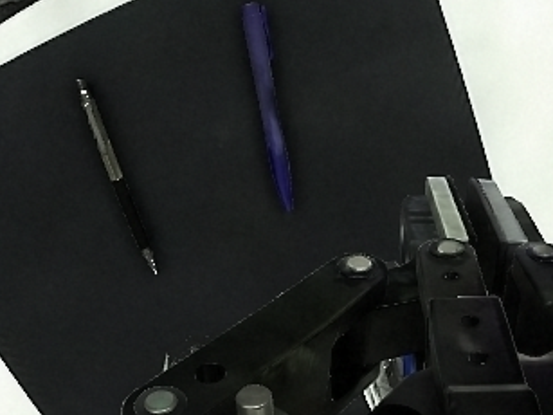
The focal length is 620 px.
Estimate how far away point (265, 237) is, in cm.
40.4
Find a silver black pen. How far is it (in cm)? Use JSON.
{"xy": [117, 181], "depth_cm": 35.8}
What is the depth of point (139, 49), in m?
0.347
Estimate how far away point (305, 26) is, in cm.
36.9
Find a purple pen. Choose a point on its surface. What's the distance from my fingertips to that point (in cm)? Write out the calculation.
Where the fingertips would meet: at (456, 210), depth ≈ 16.7 cm
Purple pen: at (258, 42), depth ≈ 35.3 cm
Forward = object depth - fingertip depth = 35.3 - 16.7 = 18.6 cm
Right of the fingertips ≈ -8.1 cm
Down from the fingertips ≈ -9.8 cm
Straight-line distance = √(forward² + right² + down²) = √(18.6² + (-8.1)² + (-9.8)²) = 22.5 cm
